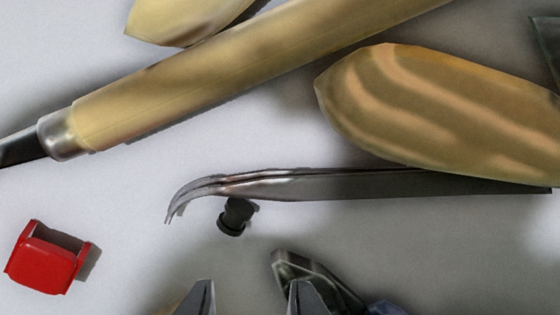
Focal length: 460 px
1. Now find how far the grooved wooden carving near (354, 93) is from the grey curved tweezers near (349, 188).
0.03 metres.
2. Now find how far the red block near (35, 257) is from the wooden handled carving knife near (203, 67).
0.07 metres.
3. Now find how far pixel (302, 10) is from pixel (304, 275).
0.07 metres.
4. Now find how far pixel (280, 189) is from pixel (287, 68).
0.03 metres.
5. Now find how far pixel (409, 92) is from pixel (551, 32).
0.03 metres.
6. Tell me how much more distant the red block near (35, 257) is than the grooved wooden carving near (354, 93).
0.02 metres.
